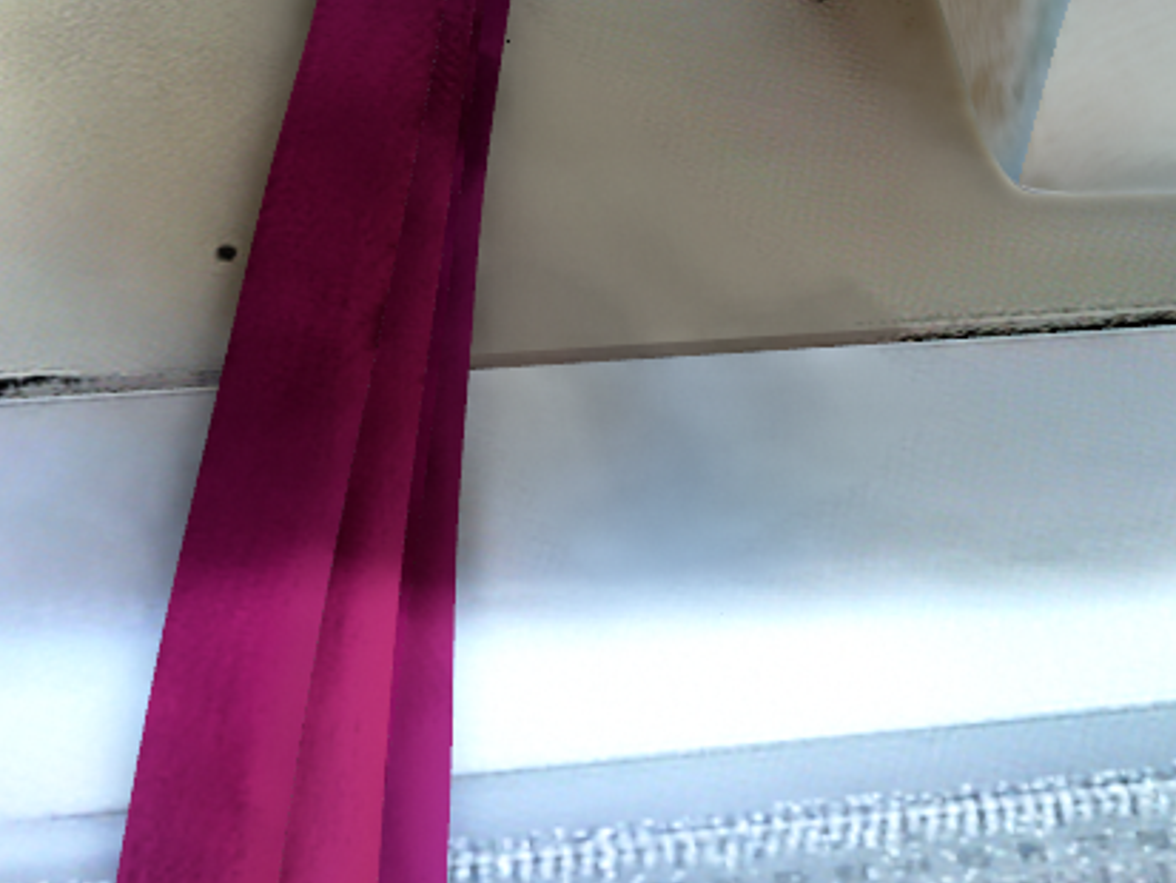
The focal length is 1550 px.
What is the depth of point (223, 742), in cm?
23.3
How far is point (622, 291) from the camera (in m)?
0.288
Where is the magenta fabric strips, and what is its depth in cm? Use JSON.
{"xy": [237, 665], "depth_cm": 23.8}
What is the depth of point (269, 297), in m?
0.267
